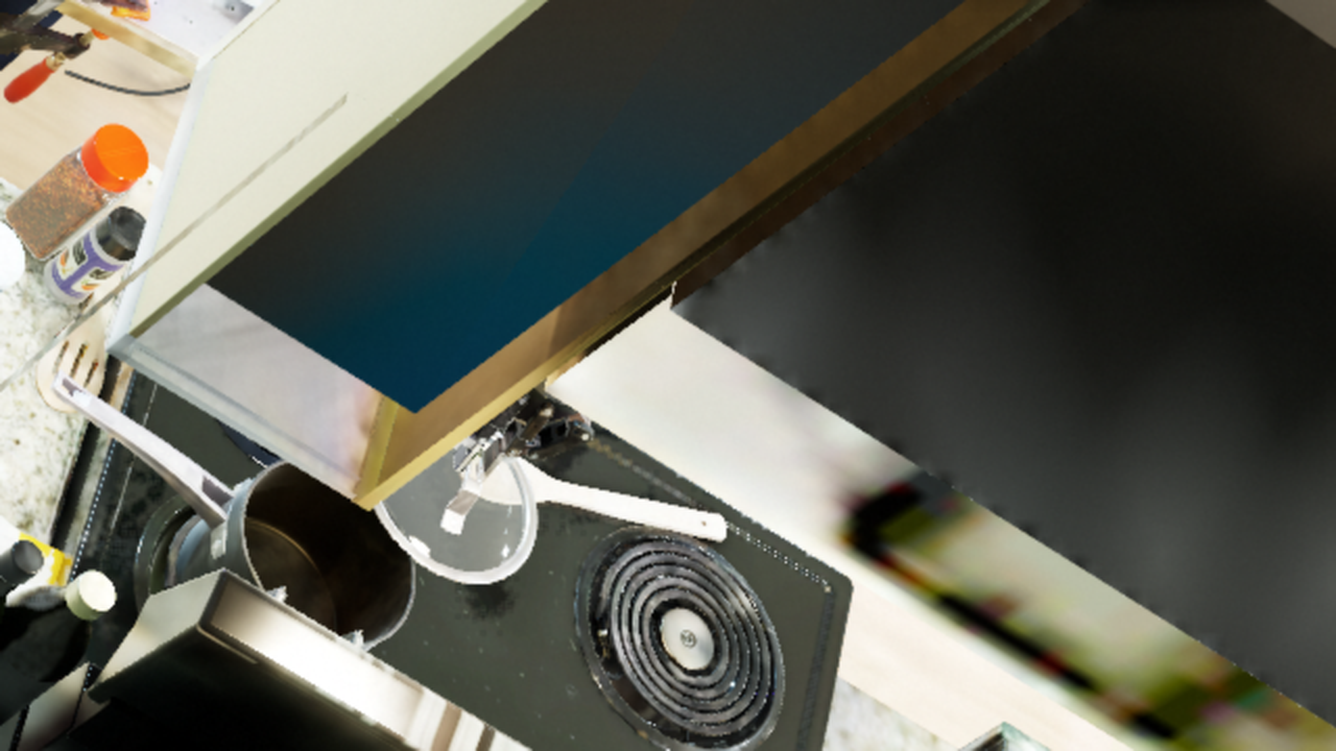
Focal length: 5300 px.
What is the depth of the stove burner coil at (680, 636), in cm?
490.2
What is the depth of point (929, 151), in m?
3.506
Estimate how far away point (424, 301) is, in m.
3.771
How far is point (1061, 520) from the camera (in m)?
3.782
